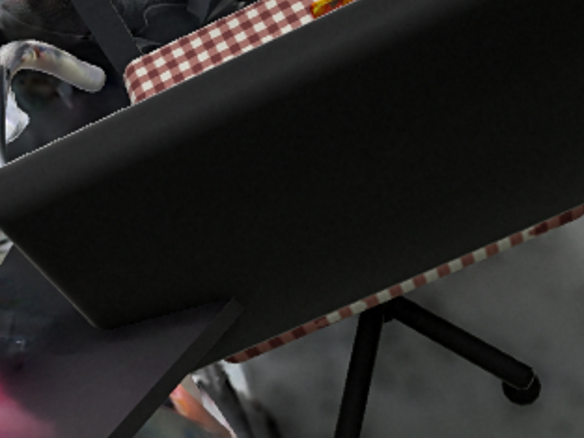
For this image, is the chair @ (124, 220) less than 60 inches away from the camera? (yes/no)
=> Yes
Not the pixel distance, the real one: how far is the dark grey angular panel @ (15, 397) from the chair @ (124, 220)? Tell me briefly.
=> 5.8 inches or so.
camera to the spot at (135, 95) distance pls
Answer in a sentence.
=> The depth is 42.9 inches.
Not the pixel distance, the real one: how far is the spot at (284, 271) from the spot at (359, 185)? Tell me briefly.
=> ~3.6 inches
